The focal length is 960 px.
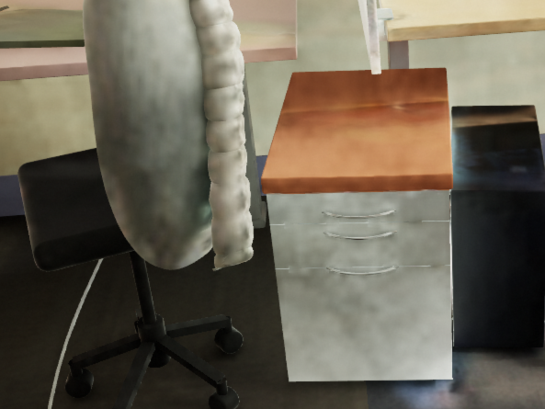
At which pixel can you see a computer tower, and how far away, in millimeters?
[498,156], 2208 millimeters

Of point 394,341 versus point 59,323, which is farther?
point 59,323

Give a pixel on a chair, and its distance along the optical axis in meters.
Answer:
(191, 153), 1.715 meters

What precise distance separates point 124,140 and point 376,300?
2.336 feet

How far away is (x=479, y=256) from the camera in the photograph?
216.7 cm

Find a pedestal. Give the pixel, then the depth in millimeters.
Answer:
(390, 262), 2054 millimeters

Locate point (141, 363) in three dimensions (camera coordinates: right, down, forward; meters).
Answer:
(-0.288, 0.354, 2.210)

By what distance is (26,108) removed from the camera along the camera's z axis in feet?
9.706

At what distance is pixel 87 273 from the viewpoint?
2803 mm

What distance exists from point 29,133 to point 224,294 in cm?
83.5

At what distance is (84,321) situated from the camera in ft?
8.553

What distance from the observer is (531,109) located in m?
2.404

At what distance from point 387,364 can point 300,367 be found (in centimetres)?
19.9

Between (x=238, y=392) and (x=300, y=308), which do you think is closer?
(x=300, y=308)

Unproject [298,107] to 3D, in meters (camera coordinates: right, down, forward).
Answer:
(0.061, -0.229, 2.273)

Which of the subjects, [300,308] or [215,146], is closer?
[215,146]

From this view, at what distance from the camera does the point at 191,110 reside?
1.681 meters

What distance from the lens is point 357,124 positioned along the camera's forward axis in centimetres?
216.1

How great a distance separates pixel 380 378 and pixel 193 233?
664mm

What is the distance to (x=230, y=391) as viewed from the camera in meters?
2.213
